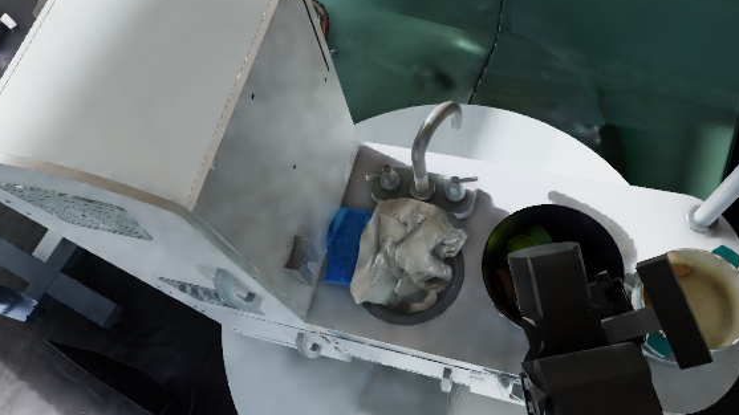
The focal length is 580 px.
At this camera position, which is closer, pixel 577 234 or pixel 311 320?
pixel 577 234

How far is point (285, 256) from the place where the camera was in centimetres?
71.0

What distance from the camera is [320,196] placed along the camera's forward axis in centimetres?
79.3

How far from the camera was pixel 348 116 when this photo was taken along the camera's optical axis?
846 mm

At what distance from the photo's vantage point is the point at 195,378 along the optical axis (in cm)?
203.0

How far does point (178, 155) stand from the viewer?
1.677 ft

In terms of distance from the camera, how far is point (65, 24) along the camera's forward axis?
599 mm

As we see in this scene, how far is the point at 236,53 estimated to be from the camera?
0.548 m

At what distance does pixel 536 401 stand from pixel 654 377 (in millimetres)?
431

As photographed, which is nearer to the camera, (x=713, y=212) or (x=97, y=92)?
(x=97, y=92)

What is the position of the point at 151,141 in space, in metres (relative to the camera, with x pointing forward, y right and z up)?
(0.522, -0.195, 0.060)

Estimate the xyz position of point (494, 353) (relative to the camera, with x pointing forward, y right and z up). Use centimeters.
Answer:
(76.6, 16.6, -19.5)

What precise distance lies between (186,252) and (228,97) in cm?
17.7

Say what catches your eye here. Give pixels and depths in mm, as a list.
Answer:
- crumpled cloth (405,228): 806 mm
- blue sponge (338,247): 840 mm

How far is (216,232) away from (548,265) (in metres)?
0.295

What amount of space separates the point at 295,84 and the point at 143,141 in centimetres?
18.5

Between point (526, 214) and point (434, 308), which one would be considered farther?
point (434, 308)

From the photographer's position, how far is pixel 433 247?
79.7cm
